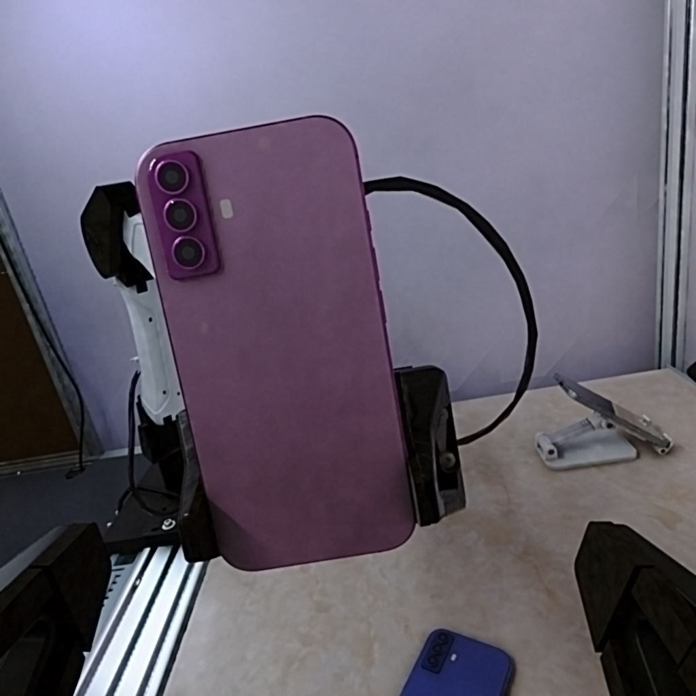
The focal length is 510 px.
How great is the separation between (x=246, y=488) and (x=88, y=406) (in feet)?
2.813

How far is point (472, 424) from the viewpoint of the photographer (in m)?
0.781

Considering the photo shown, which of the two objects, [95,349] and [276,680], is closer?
[276,680]

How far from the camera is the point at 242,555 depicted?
179mm

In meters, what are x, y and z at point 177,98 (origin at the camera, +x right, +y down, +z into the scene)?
(-0.249, -0.364, 0.742)

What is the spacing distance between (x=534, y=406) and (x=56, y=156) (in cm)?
82.6

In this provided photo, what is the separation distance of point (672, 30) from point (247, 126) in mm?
605

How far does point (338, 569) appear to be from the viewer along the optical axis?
0.553 metres

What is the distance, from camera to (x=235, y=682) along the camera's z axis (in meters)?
0.450

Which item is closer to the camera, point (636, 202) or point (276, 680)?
point (276, 680)

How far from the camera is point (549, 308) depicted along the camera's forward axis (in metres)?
0.851

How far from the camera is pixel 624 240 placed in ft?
2.668

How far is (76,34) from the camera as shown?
0.713 m

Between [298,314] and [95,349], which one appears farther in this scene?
[95,349]

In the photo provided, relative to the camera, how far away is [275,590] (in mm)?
541

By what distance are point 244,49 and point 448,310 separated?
495mm

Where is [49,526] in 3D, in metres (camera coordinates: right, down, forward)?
(-0.430, 0.257, 0.733)
